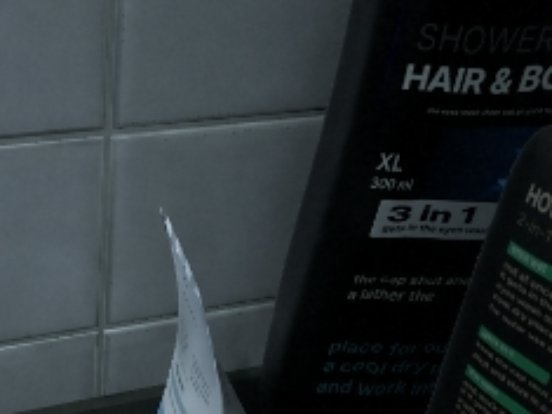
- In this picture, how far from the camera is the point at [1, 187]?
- Around 0.23 m.
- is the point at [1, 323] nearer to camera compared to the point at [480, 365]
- No.
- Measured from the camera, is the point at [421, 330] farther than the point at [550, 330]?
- Yes.
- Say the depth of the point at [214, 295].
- Around 0.29 m.
